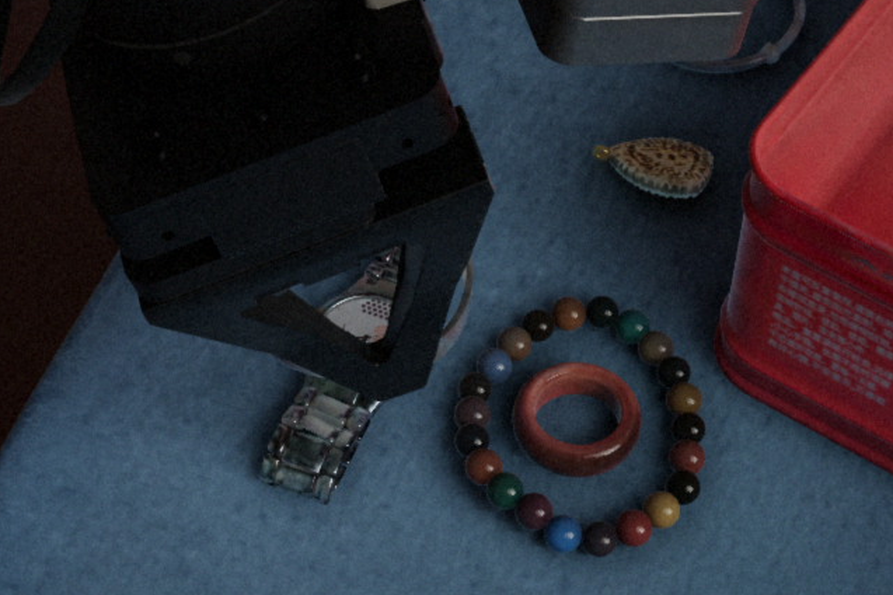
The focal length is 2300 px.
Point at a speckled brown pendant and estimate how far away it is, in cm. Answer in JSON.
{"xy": [689, 169], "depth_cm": 57.5}
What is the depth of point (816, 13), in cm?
62.4
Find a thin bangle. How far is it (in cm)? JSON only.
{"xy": [771, 55], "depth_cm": 60.7}
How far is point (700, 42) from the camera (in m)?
0.43
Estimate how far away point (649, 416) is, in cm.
53.6
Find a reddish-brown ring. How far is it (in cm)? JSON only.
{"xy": [623, 446], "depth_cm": 52.2}
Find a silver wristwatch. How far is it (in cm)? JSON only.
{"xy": [314, 470], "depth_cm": 51.8}
